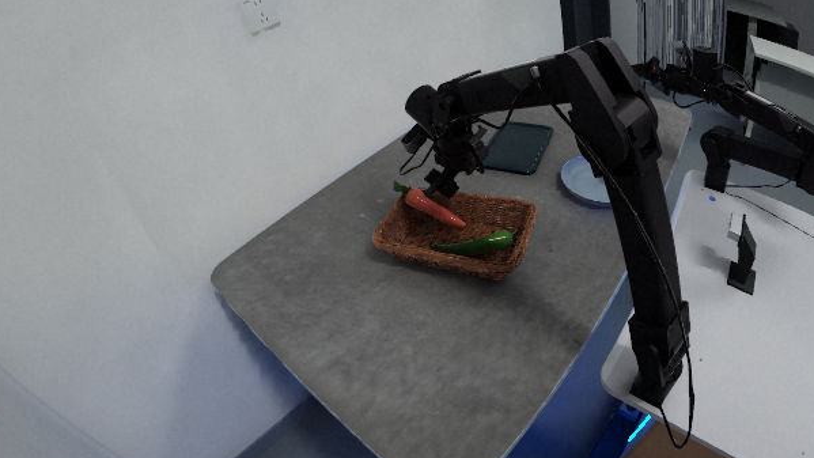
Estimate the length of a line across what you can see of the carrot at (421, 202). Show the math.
True size ≈ 15.8 cm
Edges: (393, 182), (455, 226)
Size in the image = √((455 − 393)² + (226 − 182)²) = 76 px
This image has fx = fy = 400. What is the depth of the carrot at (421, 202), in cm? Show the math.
Distance = focal length × true size / size in the image = 400 × 15.8 / 76 = 83.2 cm
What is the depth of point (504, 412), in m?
0.507
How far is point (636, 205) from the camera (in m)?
0.326
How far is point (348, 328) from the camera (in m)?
0.703
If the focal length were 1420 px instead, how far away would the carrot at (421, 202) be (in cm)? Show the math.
Distance = focal length × true size / size in the image = 1420 × 15.8 / 76 = 295.2 cm
